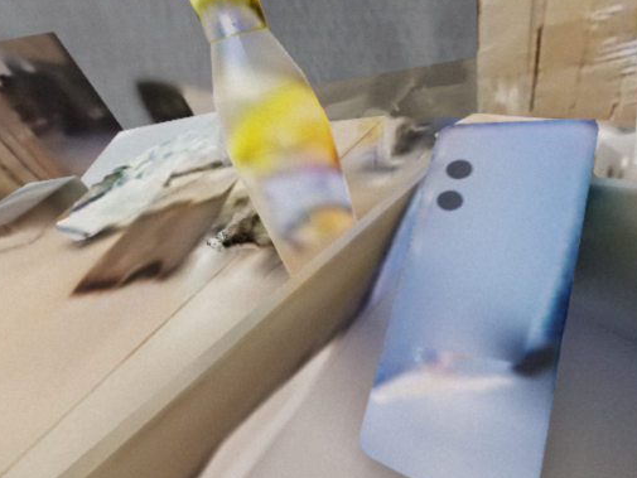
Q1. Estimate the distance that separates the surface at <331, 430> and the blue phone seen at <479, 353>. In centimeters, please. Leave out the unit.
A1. 8.4

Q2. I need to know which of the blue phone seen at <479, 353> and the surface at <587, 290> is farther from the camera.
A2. surface at <587, 290>

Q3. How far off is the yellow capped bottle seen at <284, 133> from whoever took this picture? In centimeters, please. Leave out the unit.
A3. 16.6

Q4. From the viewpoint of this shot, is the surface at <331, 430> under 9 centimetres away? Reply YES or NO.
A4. NO

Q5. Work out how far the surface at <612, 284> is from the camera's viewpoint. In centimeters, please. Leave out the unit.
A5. 12.0

